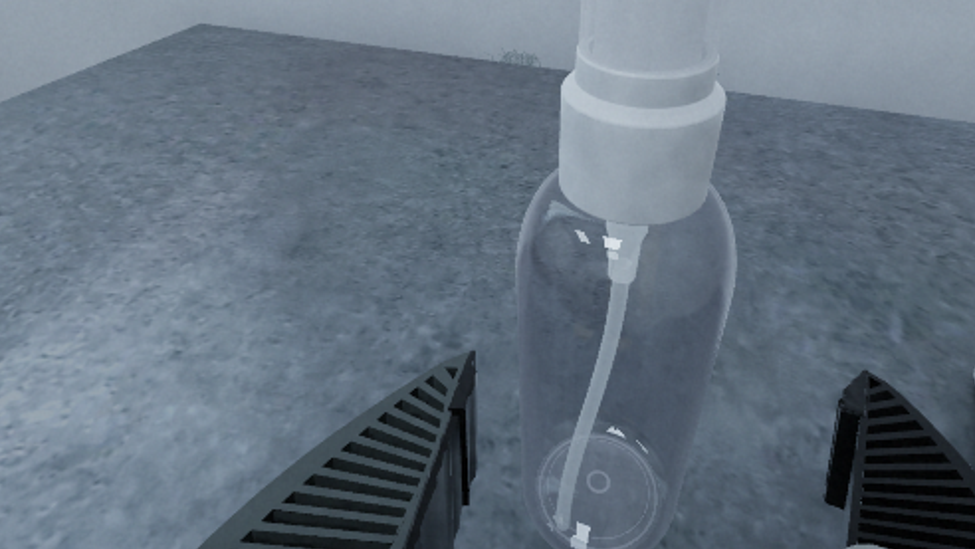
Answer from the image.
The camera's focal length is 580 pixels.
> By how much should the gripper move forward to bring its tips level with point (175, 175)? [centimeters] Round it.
17 centimeters.
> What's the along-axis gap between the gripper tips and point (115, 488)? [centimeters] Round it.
Point (115, 488) is 3 centimeters ahead.
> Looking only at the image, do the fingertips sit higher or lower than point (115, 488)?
In the image, the fingertips appear higher than point (115, 488).
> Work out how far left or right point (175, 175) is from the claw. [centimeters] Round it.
17 centimeters left.
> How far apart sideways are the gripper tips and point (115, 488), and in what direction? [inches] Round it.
Roughly 4 inches left.
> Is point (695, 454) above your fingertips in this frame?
No.
